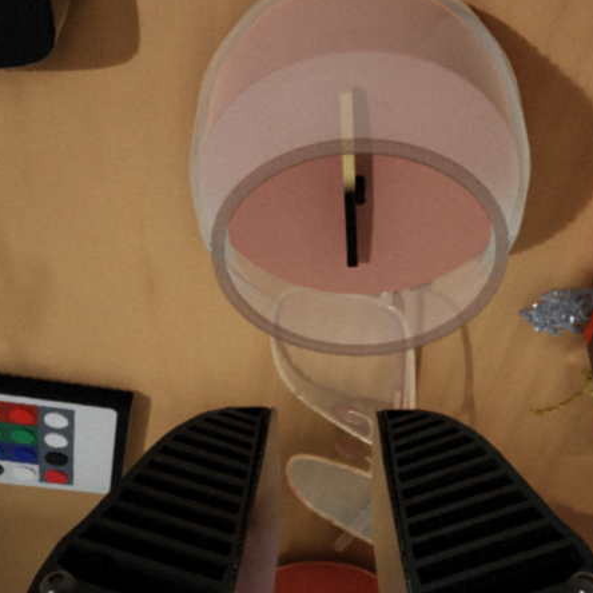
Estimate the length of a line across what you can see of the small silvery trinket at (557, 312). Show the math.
Physical size ≈ 1.9 cm
Opposite edges: (523, 316), (592, 308)
Size in pixels = √((592 − 523)² + (316 − 308)²) = 69 px
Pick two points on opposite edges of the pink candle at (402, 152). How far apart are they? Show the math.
Physical size ≈ 6.3 cm
Opposite edges: (191, 192), (526, 129)
Size in pixels = √((526 − 191)² + (192 − 129)²) = 341 px
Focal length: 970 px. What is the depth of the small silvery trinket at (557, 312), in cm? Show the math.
Depth = focal length × physical size / size in pixels = 970 × 1.9 / 69 = 26.7 cm
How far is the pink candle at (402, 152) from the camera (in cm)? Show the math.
Depth = focal length × physical size / size in pixels = 970 × 6.3 / 341 = 17.9 cm
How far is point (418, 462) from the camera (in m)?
0.13
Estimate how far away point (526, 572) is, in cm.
11.5
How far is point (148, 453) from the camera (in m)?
0.13
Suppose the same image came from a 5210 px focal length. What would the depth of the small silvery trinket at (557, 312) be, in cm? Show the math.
Depth = focal length × physical size / size in pixels = 5210 × 1.9 / 69 = 143.5 cm
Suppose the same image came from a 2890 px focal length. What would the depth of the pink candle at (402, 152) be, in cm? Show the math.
Depth = focal length × physical size / size in pixels = 2890 × 6.3 / 341 = 53.4 cm
